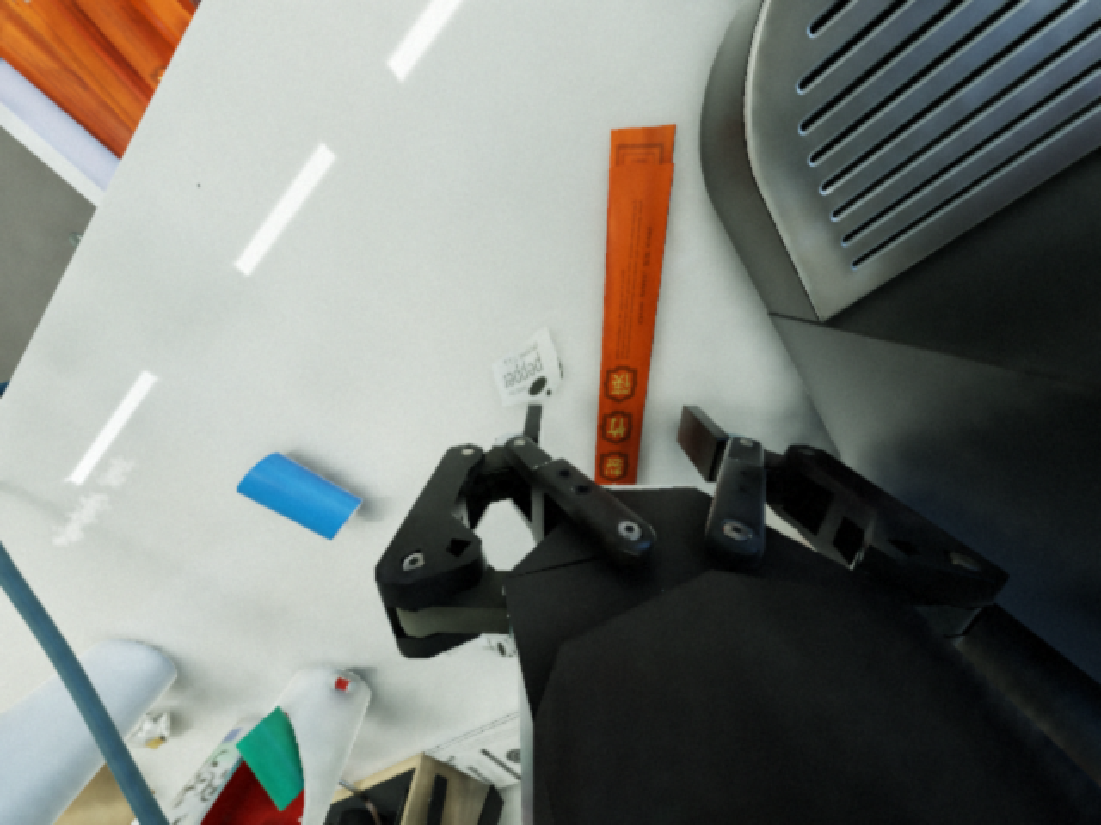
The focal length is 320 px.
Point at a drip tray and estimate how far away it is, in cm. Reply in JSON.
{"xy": [752, 220], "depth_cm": 13.1}
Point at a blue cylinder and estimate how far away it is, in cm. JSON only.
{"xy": [272, 480], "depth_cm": 19.2}
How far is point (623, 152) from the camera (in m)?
0.142
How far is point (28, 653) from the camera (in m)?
0.315
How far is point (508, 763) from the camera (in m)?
0.380
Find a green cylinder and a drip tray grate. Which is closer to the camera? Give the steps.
Green cylinder: pixel (277, 746), depth ≈ 25.3 cm
Drip tray grate: pixel (778, 114), depth ≈ 10.6 cm
Compare the depths: 10.6 < 25.3
Closer: drip tray grate
